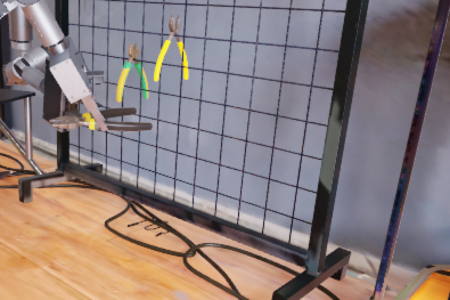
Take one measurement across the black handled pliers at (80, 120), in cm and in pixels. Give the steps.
True span ~ 9.1 cm
Edges: (52, 119), (96, 121)
Span in pixels = sqrt((96 - 52)**2 + (121 - 119)**2) = 44 px
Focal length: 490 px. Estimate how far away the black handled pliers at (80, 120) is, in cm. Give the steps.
Depth = focal length * true span / span in pixels = 490 * 9.1 / 44 = 101.3 cm
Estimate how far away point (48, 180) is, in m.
1.504
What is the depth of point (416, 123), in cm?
72.2
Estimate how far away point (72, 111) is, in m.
1.159
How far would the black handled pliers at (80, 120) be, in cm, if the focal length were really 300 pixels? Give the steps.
Depth = focal length * true span / span in pixels = 300 * 9.1 / 44 = 62.0 cm
